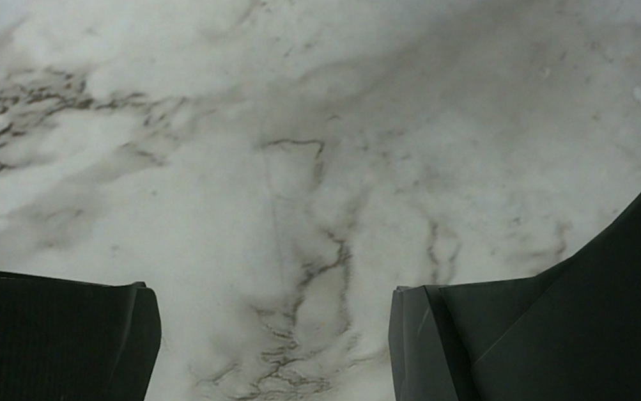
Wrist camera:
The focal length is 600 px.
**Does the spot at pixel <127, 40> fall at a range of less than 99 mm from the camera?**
No.

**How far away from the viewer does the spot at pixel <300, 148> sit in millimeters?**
The spot at pixel <300, 148> has a depth from the camera of 155 mm.

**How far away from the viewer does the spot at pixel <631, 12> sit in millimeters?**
Looking through the camera, the spot at pixel <631, 12> is about 146 mm away.

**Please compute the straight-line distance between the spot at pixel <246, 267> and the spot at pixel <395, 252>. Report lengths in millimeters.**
The vector from the spot at pixel <246, 267> to the spot at pixel <395, 252> has a length of 40 mm.

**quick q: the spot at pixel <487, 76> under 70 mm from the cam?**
No.

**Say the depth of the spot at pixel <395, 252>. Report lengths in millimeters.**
In this image, the depth of the spot at pixel <395, 252> is roughly 157 mm.

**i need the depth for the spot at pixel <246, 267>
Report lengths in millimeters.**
The camera is separated from the spot at pixel <246, 267> by 160 mm.

